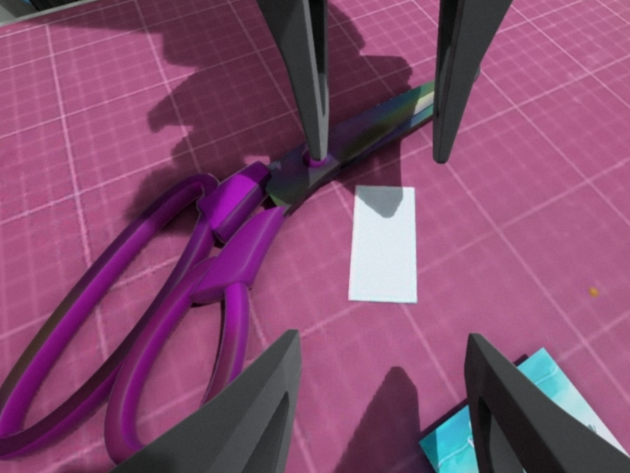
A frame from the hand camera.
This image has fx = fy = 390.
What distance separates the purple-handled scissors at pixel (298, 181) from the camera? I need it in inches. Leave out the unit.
6.3
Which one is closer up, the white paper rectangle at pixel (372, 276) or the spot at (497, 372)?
spot at (497, 372)
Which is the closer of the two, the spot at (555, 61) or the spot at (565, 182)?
spot at (565, 182)
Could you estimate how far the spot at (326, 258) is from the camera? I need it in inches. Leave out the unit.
6.1
